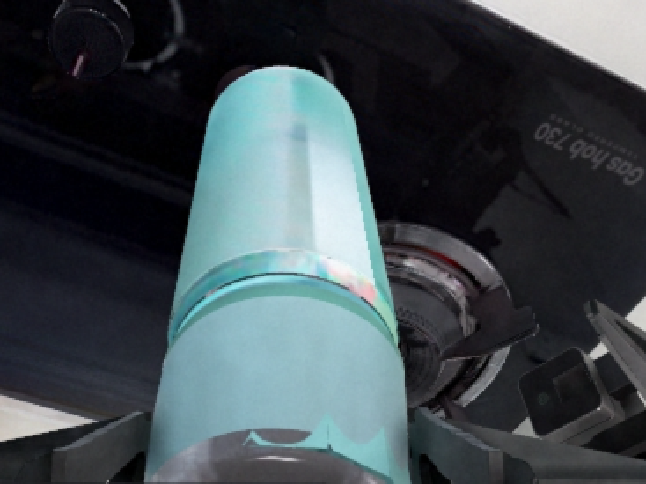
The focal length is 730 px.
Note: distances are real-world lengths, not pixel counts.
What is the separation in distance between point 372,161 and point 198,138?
0.354 feet

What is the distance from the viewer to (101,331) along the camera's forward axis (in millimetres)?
519

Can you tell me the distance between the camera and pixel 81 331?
518mm

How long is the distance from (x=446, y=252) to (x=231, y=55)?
19.6 cm

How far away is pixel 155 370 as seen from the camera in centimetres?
54.5

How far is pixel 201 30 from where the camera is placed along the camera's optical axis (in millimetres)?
399

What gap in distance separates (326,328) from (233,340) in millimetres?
22

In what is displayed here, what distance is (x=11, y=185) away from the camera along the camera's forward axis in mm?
445

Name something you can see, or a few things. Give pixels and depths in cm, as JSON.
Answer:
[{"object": "black knob", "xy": [104, 36], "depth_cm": 35.7}, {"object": "teal thermos flask", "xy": [277, 169], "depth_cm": 23.5}]

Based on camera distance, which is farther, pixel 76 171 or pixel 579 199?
pixel 579 199

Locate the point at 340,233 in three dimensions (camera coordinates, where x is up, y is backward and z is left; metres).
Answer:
(0.003, -0.210, -0.005)

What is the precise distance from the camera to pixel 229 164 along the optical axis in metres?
0.249

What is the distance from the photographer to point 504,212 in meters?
0.482

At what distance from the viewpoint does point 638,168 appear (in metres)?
0.470

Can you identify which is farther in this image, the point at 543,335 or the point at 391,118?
the point at 543,335

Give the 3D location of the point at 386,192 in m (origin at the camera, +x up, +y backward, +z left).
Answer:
(0.032, -0.467, -0.040)

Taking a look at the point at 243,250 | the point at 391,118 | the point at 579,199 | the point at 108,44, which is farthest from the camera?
the point at 579,199

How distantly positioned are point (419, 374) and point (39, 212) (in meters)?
0.288
